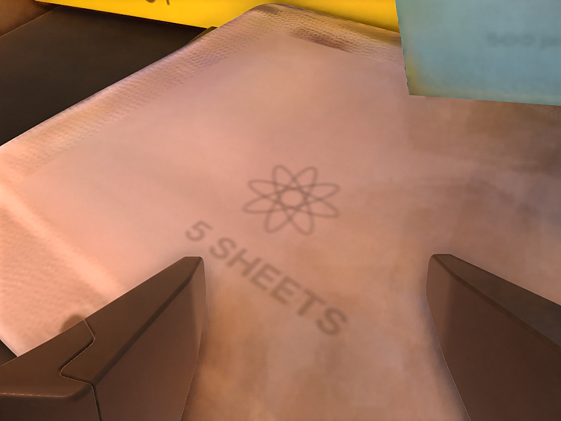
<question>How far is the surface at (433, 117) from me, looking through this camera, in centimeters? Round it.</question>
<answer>Approx. 16 centimeters</answer>
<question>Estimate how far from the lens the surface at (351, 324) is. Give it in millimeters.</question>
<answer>Approx. 113 millimeters</answer>
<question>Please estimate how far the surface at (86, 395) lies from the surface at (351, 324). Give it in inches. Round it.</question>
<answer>Approx. 3 inches</answer>
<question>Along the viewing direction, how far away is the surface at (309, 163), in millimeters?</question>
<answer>Approx. 150 millimeters</answer>
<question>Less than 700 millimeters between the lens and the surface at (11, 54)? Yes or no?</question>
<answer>Yes</answer>
